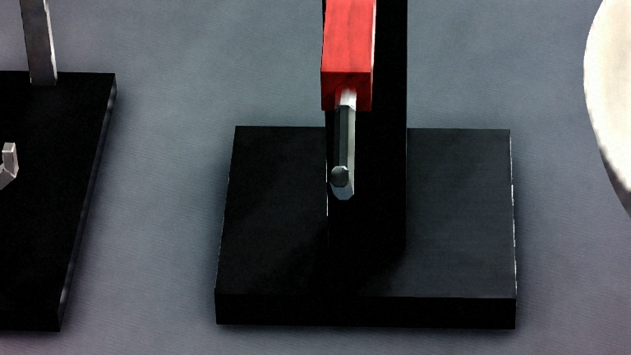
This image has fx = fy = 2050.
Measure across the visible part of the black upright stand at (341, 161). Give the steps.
Real size ≈ 8.4 cm
Endpoints: (231, 160), (511, 165)
Size in the image = √((511 - 231)² + (165 - 160)²) = 280 px
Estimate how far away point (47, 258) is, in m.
0.588
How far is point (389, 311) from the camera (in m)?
0.570
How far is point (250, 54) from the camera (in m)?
0.677
